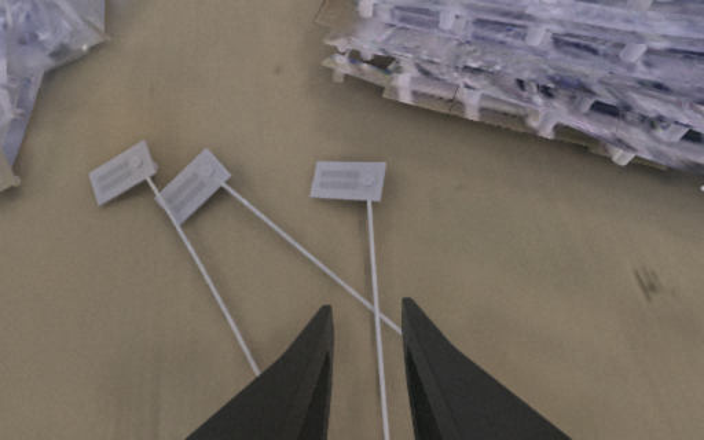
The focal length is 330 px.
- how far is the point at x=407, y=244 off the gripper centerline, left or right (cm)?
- 2.1 cm to the right
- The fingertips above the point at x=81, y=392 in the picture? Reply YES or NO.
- YES
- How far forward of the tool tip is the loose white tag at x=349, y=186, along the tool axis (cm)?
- about 7.1 cm
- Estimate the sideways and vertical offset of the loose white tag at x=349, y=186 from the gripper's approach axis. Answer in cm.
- 0.8 cm to the left and 1.9 cm up
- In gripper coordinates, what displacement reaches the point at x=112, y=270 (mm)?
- 128 mm to the left, 18 mm down and 47 mm forward
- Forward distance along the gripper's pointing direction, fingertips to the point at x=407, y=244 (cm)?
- about 5.5 cm
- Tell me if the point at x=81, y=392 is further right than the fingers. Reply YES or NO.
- NO
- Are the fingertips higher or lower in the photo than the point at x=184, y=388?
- higher
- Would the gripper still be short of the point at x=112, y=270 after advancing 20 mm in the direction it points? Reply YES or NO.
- YES
